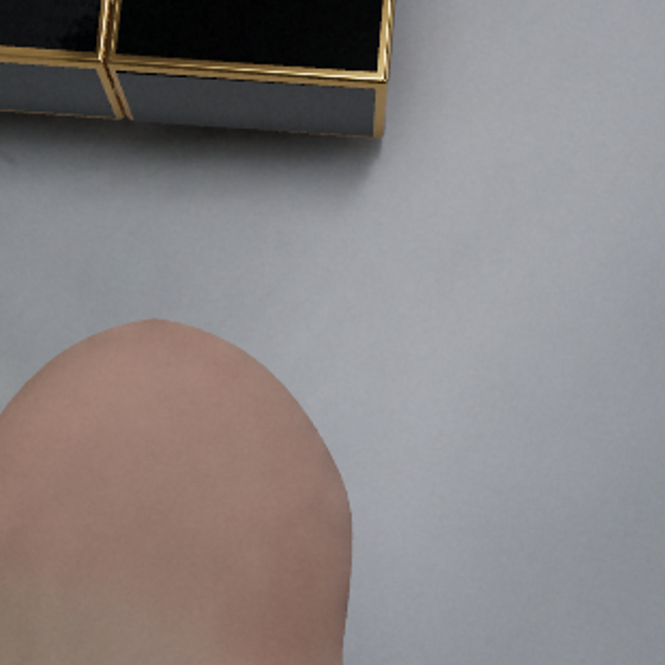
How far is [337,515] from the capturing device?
135mm

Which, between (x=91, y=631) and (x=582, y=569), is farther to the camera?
(x=582, y=569)

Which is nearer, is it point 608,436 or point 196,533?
point 196,533

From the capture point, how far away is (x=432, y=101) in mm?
238

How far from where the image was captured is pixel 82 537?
124mm

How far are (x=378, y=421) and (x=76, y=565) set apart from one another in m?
0.11

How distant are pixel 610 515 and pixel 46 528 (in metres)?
0.12

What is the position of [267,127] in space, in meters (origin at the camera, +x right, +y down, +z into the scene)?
(-0.009, -0.029, 0.234)

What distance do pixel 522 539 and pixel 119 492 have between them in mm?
111

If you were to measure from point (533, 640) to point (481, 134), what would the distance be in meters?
0.07

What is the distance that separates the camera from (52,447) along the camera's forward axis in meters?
0.13

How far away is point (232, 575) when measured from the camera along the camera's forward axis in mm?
125

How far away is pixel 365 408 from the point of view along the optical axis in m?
0.23

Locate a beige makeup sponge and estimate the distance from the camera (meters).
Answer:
(99,616), 0.124 meters

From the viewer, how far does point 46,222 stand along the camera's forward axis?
0.23 metres

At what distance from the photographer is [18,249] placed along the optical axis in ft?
0.77

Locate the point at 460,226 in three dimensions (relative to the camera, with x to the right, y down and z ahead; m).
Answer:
(0.018, -0.015, 0.235)
